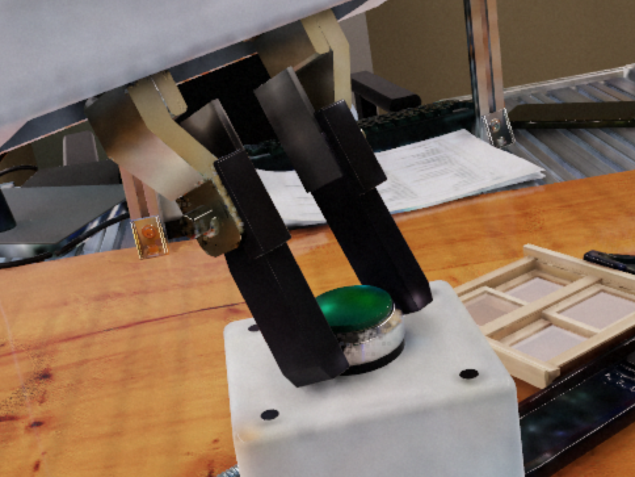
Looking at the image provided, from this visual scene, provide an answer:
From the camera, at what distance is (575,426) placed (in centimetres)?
53.6

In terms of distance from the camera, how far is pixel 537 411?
0.551 metres

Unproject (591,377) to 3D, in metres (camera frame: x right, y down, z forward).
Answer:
(0.166, 0.084, 0.576)

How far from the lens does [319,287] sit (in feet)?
2.620

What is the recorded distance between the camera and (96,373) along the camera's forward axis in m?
0.711

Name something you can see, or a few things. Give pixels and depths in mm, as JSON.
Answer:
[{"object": "white printed papers", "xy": [417, 171], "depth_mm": 1032}, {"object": "black slab", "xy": [520, 121], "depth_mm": 1137}]

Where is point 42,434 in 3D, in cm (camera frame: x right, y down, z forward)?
(-18.9, 13.4, 63.8)

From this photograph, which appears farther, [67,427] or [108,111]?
[67,427]

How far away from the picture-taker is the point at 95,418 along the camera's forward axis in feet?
2.125

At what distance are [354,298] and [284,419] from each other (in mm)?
42

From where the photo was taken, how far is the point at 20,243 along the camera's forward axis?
3.232 ft

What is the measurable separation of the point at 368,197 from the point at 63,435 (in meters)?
0.439

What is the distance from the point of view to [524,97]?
50.48 inches

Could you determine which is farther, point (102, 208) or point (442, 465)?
point (102, 208)

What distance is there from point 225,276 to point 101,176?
1.485ft

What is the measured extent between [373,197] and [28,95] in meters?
0.105

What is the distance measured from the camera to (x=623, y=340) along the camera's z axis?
0.599m

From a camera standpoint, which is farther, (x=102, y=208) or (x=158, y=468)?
(x=102, y=208)
